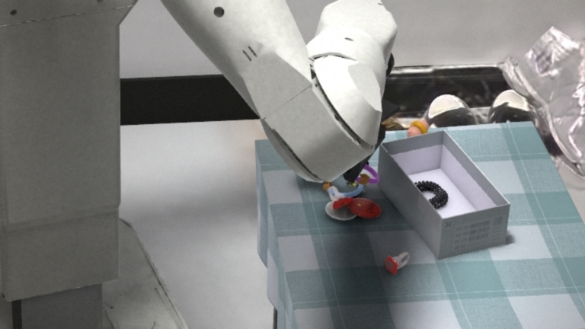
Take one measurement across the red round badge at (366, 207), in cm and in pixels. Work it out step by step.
Physical span ≈ 4.5 cm
Endpoints: (348, 207), (380, 207)
Apparent span = 380 − 348 = 32 px
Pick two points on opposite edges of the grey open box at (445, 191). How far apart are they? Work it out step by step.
Physical span ≈ 11.8 cm
Endpoints: (407, 222), (477, 166)
Apparent span = √((477 − 407)² + (222 − 166)²) = 90 px
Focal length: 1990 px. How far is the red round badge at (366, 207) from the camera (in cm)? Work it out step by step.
Depth = focal length × physical span ÷ apparent span = 1990 × 4.5 ÷ 32 = 279.8 cm
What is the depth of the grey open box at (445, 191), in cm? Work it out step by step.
Depth = focal length × physical span ÷ apparent span = 1990 × 11.8 ÷ 90 = 260.9 cm
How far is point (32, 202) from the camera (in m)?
2.473
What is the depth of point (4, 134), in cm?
240.3
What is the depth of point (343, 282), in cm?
251.5
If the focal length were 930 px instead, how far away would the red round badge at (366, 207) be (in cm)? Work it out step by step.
Depth = focal length × physical span ÷ apparent span = 930 × 4.5 ÷ 32 = 130.8 cm
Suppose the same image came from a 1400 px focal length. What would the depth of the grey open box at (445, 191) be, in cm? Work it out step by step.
Depth = focal length × physical span ÷ apparent span = 1400 × 11.8 ÷ 90 = 183.6 cm
